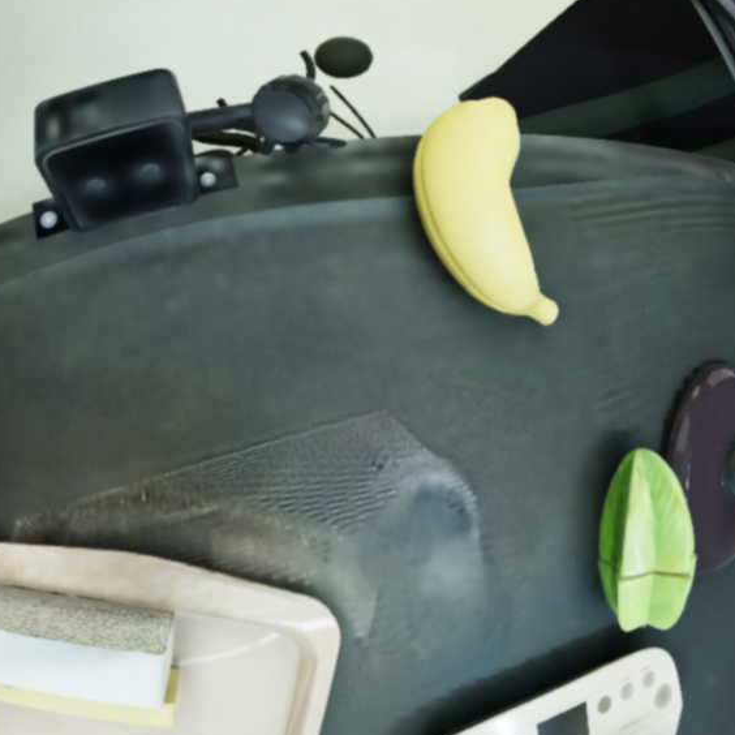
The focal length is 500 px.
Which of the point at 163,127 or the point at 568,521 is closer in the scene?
the point at 163,127

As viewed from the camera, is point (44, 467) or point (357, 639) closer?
point (44, 467)

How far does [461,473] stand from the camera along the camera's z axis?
0.620 ft

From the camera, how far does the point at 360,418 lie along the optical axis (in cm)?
17.9

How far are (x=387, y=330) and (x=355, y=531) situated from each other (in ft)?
0.242

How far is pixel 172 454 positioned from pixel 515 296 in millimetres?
132

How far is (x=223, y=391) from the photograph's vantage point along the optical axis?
0.547 ft

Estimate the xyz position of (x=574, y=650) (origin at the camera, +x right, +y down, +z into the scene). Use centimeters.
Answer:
(10.7, 12.7, 20.2)

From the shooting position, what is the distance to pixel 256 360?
0.171 meters

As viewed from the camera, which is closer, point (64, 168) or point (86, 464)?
point (64, 168)

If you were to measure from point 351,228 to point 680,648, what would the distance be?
28.5 centimetres

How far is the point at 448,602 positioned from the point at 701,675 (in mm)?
218

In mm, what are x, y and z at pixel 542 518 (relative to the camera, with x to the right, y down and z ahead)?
(76, 59, 199)

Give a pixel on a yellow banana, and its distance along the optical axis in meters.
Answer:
[476, 211], 0.163 meters

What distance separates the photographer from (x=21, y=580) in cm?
13.0

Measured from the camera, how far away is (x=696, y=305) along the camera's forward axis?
0.236 metres

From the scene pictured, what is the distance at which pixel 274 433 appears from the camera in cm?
17.0

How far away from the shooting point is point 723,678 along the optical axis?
0.243 m
